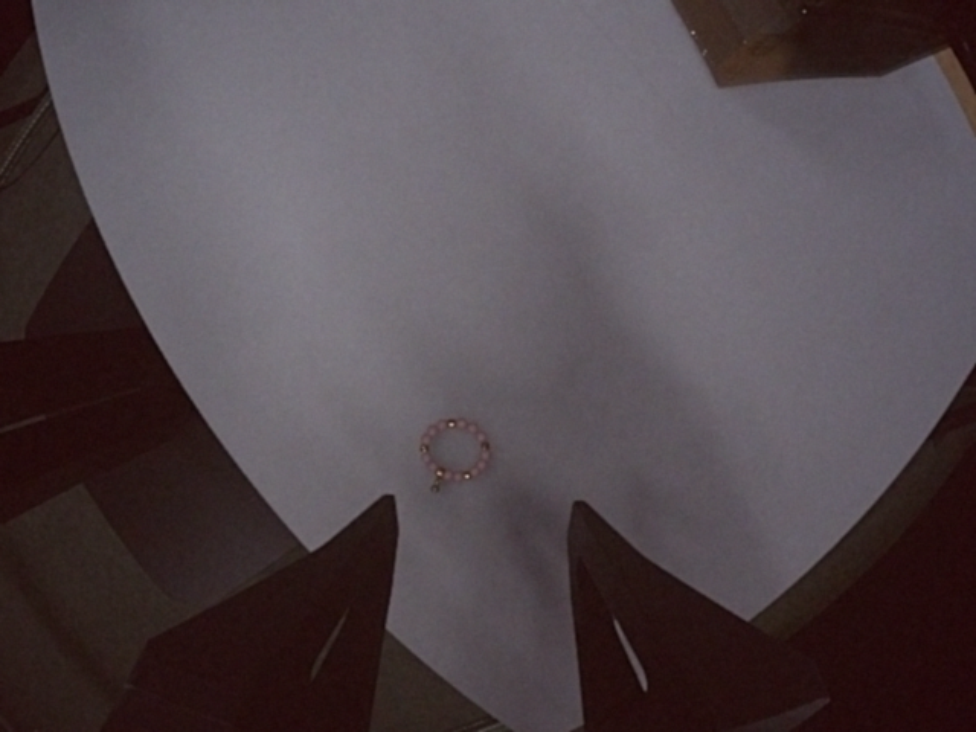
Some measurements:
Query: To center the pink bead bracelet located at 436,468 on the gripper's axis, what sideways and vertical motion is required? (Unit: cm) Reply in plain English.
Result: The alignment correction needed for the pink bead bracelet located at 436,468 in the gripper's frame is 1.9cm left and 2.2cm down.
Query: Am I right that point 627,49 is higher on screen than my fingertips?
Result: Yes.
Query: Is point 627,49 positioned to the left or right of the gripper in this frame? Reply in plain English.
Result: To center on point 627,49, the arm must translate right.
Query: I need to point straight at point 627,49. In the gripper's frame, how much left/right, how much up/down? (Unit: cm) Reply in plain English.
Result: The in-plane displacement from the gripper axis to point 627,49 amounts to 5.9cm right and 14.2cm up.
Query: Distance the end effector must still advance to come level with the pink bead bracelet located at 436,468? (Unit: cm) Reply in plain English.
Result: In the pointing direction, the distance still to close between the jaws and the pink bead bracelet located at 436,468 is 4.8cm.
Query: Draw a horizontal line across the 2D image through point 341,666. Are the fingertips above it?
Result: Yes.
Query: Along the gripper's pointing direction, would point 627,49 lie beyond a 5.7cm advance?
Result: Yes.
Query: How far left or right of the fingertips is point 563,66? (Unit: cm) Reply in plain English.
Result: Relative to the jaws, the side-to-side position of point 563,66 is 3.0cm right.
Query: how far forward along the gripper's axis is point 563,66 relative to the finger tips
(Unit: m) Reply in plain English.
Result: Point 563,66 lies ahead of the gripper tips, along the gripper axis, by 0.102m.
